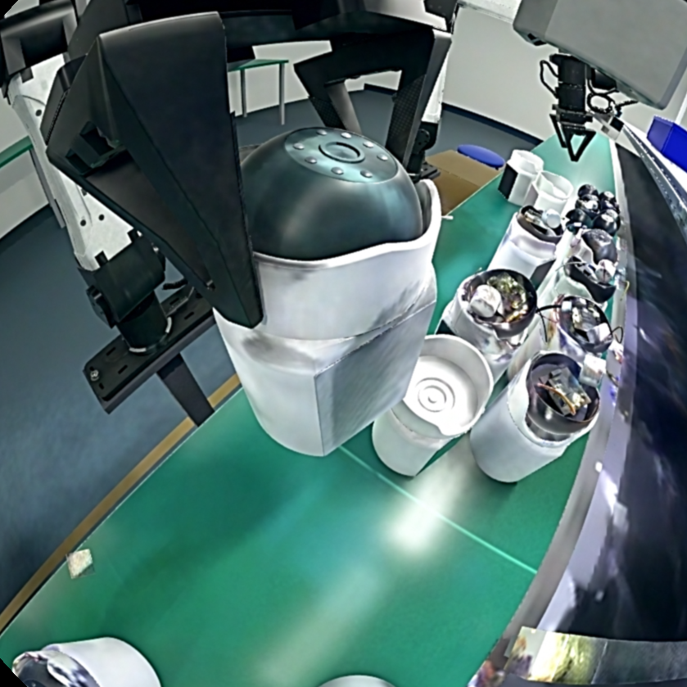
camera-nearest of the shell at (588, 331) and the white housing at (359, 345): white housing
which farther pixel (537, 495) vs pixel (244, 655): pixel (537, 495)
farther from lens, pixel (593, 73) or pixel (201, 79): pixel (593, 73)
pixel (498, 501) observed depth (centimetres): 30
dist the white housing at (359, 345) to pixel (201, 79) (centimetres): 9
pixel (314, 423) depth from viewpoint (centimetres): 14
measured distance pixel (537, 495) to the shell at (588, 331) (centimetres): 19
